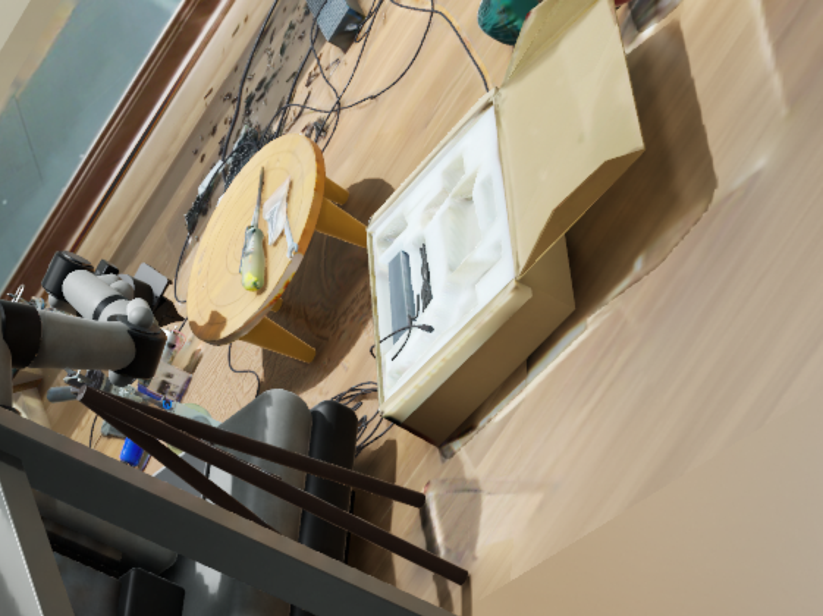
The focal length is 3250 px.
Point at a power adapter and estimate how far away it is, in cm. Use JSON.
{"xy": [338, 19], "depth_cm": 523.1}
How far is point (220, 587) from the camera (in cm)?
435.1
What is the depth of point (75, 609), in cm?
435.2
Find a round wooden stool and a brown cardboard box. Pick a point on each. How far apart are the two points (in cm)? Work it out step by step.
Round wooden stool: at (231, 302), depth ≈ 485.6 cm
Brown cardboard box: at (574, 96), depth ≈ 431.0 cm
Difference in the image plane ≈ 53.2 cm
Depth difference = 485.6 - 431.0 = 54.6 cm
Straight-line distance = sqrt(difference in the image plane^2 + depth difference^2) = sqrt(53.2^2 + 54.6^2) = 76.2 cm
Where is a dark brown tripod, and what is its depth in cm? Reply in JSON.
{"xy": [143, 426], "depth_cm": 411.3}
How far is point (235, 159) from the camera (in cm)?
541.7
